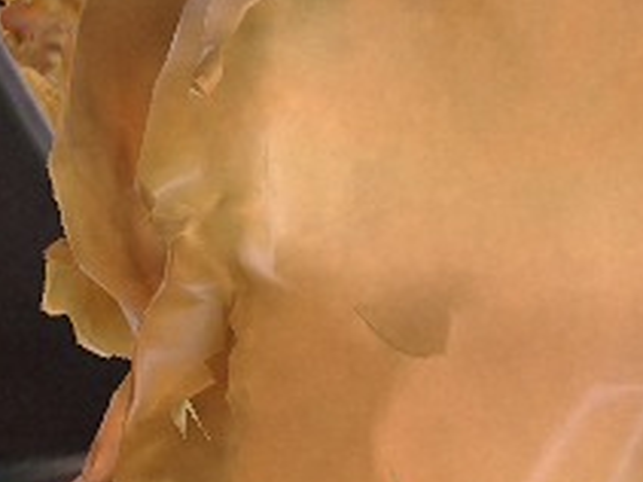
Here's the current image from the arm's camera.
depth to the surface at column 513, row 184 - 4 cm.
foreground pick, the surface at column 22, row 398 vs the surface at column 211, row 114 - The surface at column 211, row 114.
distance from camera to the surface at column 537, row 178 - 4 cm.
the surface at column 580, row 50 range from camera - 4 cm.
3D distance between the surface at column 22, row 398 and the surface at column 537, row 178 - 53 cm.
